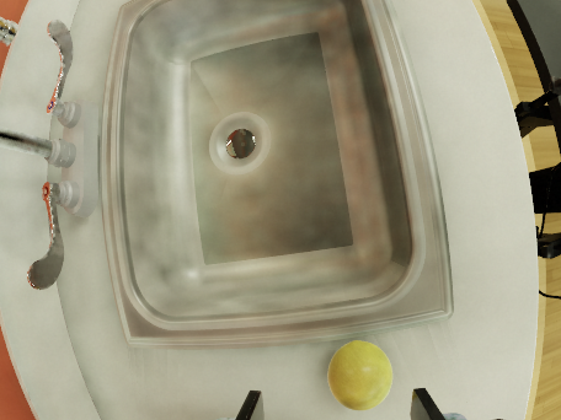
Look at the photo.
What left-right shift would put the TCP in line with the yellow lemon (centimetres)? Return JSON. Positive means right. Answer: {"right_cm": 2.6}
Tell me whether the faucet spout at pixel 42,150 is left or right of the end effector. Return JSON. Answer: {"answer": "left"}
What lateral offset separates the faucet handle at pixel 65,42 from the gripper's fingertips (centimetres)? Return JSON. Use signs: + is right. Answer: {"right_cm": -31.2}
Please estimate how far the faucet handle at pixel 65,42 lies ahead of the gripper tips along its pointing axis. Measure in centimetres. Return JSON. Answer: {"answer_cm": 3.7}
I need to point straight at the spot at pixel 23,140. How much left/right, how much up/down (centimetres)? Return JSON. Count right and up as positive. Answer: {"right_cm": -30.9, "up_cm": 18.8}
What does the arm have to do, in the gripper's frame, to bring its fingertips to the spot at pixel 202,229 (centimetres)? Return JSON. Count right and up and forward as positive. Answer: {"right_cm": -17.5, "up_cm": 10.0, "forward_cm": 22.2}
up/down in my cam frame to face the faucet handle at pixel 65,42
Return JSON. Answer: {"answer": "up"}
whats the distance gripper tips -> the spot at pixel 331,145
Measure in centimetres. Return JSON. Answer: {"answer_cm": 29.9}
